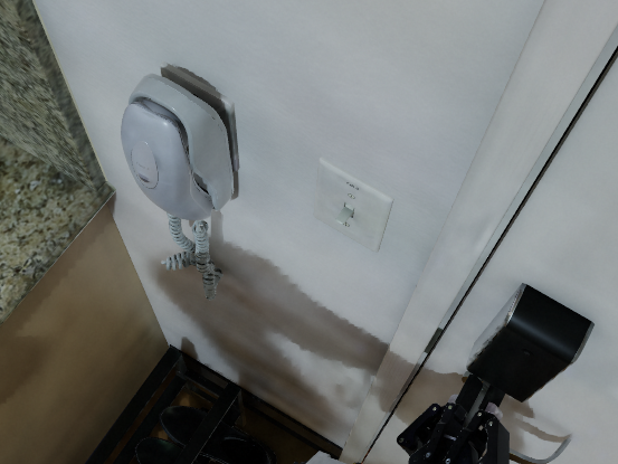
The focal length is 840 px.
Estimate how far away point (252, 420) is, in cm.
179.5
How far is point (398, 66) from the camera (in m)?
0.54
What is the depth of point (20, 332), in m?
1.09
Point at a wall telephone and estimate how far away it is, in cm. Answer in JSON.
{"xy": [188, 109], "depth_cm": 65.2}
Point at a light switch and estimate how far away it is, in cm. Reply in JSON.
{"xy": [344, 190], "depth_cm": 71.4}
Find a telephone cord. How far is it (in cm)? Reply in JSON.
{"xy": [200, 255], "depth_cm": 97.1}
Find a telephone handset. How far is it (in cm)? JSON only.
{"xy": [159, 181], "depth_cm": 69.4}
